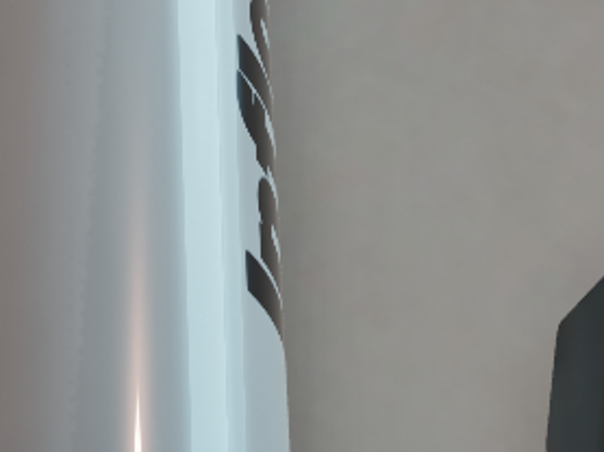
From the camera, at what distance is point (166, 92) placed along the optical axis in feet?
0.46

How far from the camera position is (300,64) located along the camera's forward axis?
18.2 centimetres

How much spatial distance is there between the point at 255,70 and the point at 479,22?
0.04 meters

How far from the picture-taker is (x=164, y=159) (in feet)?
0.45

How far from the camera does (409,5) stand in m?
0.19

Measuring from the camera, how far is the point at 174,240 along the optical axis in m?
0.13

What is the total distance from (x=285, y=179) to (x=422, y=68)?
0.02 metres

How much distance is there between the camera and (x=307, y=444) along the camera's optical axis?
16.3 centimetres

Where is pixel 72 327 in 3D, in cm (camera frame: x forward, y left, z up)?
(12.9, 1.8, -0.8)

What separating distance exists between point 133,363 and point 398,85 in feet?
0.21

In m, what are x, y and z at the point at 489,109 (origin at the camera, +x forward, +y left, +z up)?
(0.181, -0.020, 0.013)

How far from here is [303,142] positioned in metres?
0.18

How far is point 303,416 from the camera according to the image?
16.4cm

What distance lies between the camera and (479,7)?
0.19 m

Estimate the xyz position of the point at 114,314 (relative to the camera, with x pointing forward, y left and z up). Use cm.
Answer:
(13.0, 1.5, -0.7)
